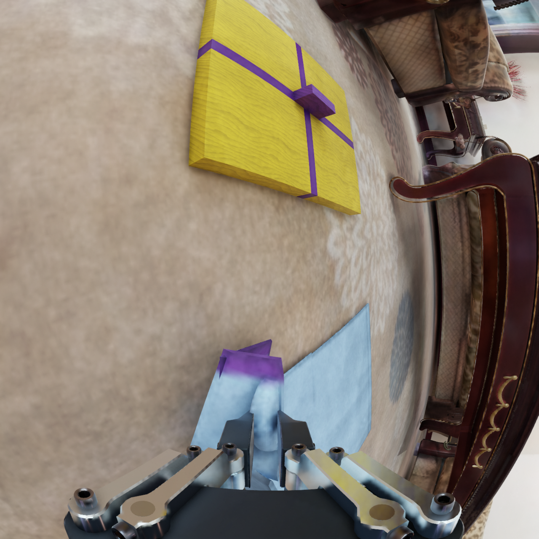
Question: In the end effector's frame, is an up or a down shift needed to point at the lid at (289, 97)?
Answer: up

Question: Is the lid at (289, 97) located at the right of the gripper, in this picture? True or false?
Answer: true

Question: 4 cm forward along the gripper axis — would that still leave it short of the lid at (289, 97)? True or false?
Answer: true

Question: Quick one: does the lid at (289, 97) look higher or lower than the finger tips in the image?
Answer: higher

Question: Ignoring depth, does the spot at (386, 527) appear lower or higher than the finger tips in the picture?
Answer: lower

